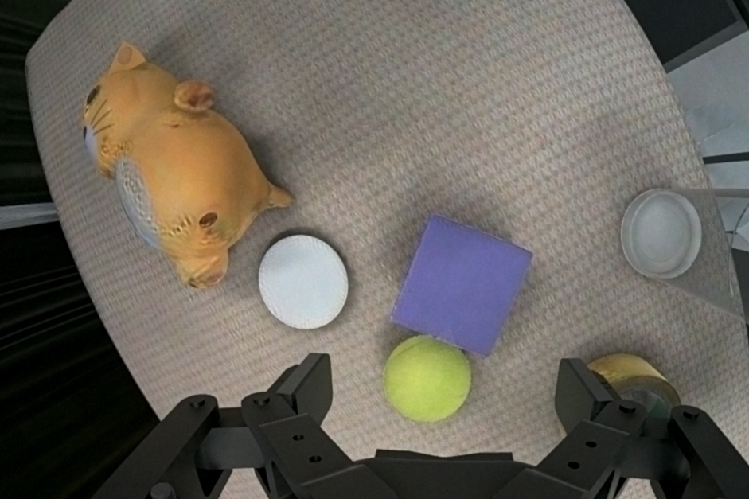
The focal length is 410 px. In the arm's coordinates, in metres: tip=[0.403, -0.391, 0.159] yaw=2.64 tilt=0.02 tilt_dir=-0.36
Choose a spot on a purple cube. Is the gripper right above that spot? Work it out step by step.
Purple cube: at (472, 274)
Going straight down, the gripper lands at: (448, 306)
Gap right in the image: about 0.014 m
Gap up in the image: about 0.020 m
Image right, in the arm's axes = (cos(yaw), sin(yaw)) = (cos(2.64), sin(2.64)) = (-0.877, 0.481)
Image up, in the arm's axes = (-sin(yaw), cos(yaw)) = (-0.481, -0.877)
Move = gap right * image right + gap up * image up = 0.014 * (-0.877, 0.481) + 0.020 * (-0.481, -0.877) = (-0.022, -0.011) m
Target = tip + move = (0.403, -0.391) + (-0.022, -0.011) = (0.381, -0.402) m
Distance to move = sqrt((-0.022)^2 + (-0.011)^2) = 0.025 m
Lined up (within 0.02 m)? 0.025 >= 0.02, so no
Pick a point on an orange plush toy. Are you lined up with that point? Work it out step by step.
Orange plush toy: at (131, 142)
Going straight down, the gripper lands at: (448, 306)
Gap right in the image: about -0.217 m
Gap up in the image: about 0.117 m
Image right, in the arm's axes = (cos(yaw), sin(yaw)) = (cos(2.64), sin(2.64)) = (-0.877, 0.481)
Image up, in the arm's axes = (-sin(yaw), cos(yaw)) = (-0.481, -0.877)
Move = gap right * image right + gap up * image up = -0.217 * (-0.877, 0.481) + 0.117 * (-0.481, -0.877) = (0.134, -0.207) m
Target = tip + move = (0.403, -0.391) + (0.134, -0.207) = (0.537, -0.598) m
Distance to move = sqrt(0.134^2 + (-0.207)^2) = 0.247 m
Lined up (within 0.02 m)? 0.247 >= 0.02, so no
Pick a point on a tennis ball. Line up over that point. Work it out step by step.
Tennis ball: at (431, 382)
Going straight down, the gripper lands at: (448, 306)
Gap right in the image: about -0.010 m
Gap up in the image: about -0.057 m
Image right, in the arm's axes = (cos(yaw), sin(yaw)) = (cos(2.64), sin(2.64)) = (-0.877, 0.481)
Image up, in the arm's axes = (-sin(yaw), cos(yaw)) = (-0.481, -0.877)
Move = gap right * image right + gap up * image up = -0.010 * (-0.877, 0.481) + (-0.057) * (-0.481, -0.877) = (0.036, 0.045) m
Target = tip + move = (0.403, -0.391) + (0.036, 0.045) = (0.439, -0.346) m
Distance to move = sqrt(0.036^2 + 0.045^2) = 0.058 m
Lined up before moving (within 0.02 m)? 0.058 >= 0.02, so no
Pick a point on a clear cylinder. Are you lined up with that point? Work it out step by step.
Clear cylinder: at (723, 265)
Going straight down, the gripper lands at: (448, 306)
Gap right in the image: about 0.139 m
Gap up in the image: about 0.041 m
Image right, in the arm's axes = (cos(yaw), sin(yaw)) = (cos(2.64), sin(2.64)) = (-0.877, 0.481)
Image up, in the arm's axes = (-sin(yaw), cos(yaw)) = (-0.481, -0.877)
Move = gap right * image right + gap up * image up = 0.139 * (-0.877, 0.481) + 0.041 * (-0.481, -0.877) = (-0.142, 0.031) m
Target = tip + move = (0.403, -0.391) + (-0.142, 0.031) = (0.261, -0.360) m
Distance to move = sqrt((-0.142)^2 + 0.031^2) = 0.145 m
Lined up (within 0.02 m)? 0.145 >= 0.02, so no
